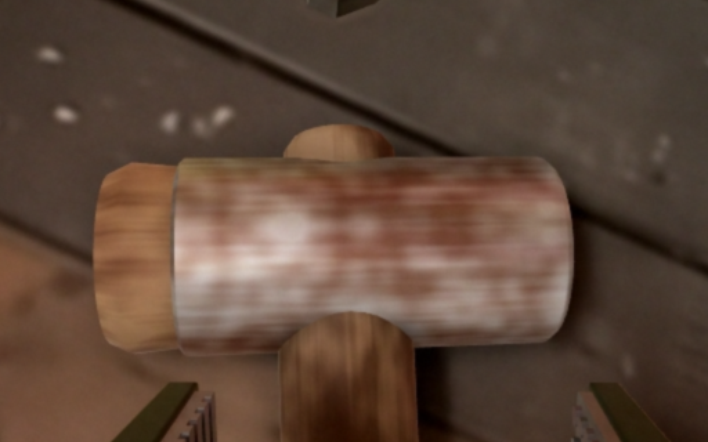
How distant is the hammer at (191, 243) from the spot at pixel (439, 307)?
0.056 metres
what depth is the hammer at (191, 243) at
0.175 metres
What depth does the camera see the spot at pixel (365, 217) at?
0.179 metres
What is the distance between the camera and the spot at pixel (162, 189)?
0.182 metres
